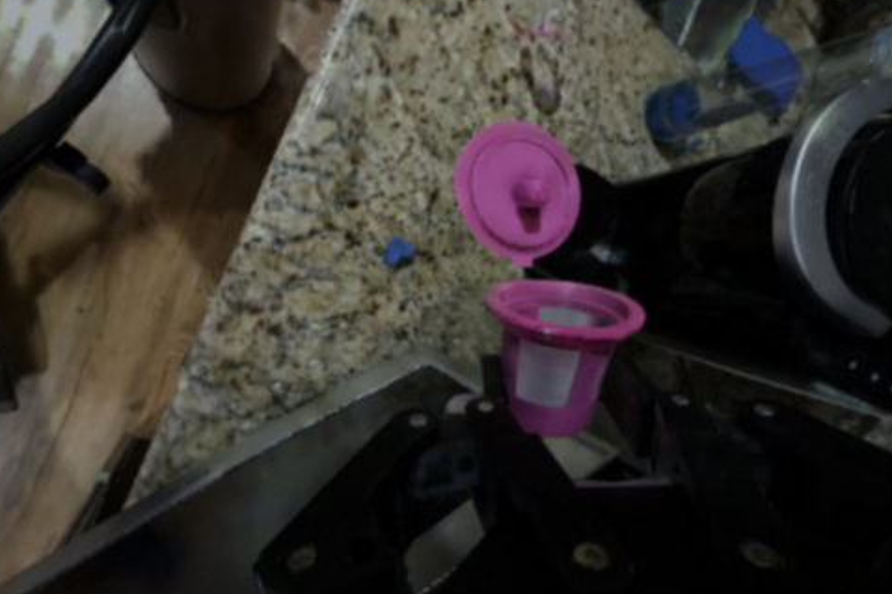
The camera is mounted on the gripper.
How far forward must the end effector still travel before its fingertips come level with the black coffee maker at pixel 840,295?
85mm
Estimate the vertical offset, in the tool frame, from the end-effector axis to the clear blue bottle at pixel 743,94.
140mm up
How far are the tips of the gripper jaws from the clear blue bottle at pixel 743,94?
445mm
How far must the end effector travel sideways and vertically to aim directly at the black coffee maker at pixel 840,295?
172mm to the right; 8mm up
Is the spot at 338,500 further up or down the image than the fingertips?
down
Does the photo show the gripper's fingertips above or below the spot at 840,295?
below
